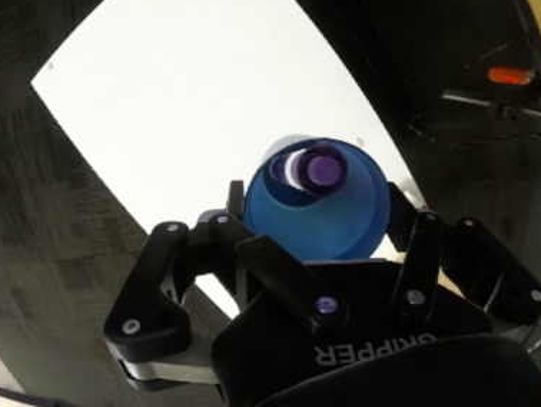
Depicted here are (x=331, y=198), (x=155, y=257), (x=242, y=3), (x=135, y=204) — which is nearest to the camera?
(x=155, y=257)

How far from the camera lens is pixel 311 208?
0.229 metres

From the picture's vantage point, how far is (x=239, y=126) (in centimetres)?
31.9

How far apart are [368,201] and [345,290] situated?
94 mm

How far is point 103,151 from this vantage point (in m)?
0.318

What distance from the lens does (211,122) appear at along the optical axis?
0.315 metres

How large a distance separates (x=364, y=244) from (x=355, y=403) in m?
0.136

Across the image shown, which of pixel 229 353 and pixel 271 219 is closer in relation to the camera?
pixel 229 353

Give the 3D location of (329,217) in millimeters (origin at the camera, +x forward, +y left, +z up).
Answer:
(208, -40, -9)

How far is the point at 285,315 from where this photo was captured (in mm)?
79

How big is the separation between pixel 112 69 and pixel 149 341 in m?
0.319

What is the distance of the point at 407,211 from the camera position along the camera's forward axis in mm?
131

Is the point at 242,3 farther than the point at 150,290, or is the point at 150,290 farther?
the point at 242,3

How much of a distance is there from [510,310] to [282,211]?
165 mm

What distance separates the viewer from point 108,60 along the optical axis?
0.284 meters

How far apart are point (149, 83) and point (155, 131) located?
0.052 m

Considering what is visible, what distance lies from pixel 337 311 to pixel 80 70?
0.359m

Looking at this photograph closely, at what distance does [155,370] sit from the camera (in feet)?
0.236

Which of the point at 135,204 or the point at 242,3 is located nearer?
the point at 242,3

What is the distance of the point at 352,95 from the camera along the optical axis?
313 millimetres

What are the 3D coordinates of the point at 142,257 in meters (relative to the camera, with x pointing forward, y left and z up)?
(0.095, 0.042, -0.018)

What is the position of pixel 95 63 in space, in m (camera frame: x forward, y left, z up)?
(0.284, 0.194, 0.154)

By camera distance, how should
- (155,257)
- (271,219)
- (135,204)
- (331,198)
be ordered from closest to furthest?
(155,257) < (271,219) < (331,198) < (135,204)
